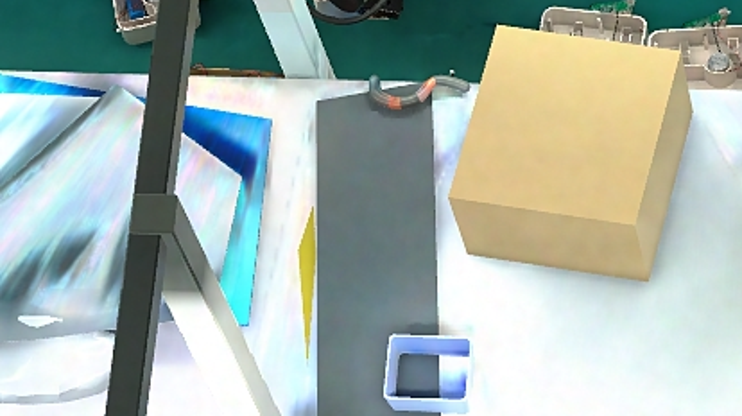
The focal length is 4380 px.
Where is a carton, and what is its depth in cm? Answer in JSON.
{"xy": [599, 131], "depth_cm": 443.6}
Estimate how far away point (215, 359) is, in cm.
420.6
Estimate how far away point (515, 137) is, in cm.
444.2
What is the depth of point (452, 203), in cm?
443.3
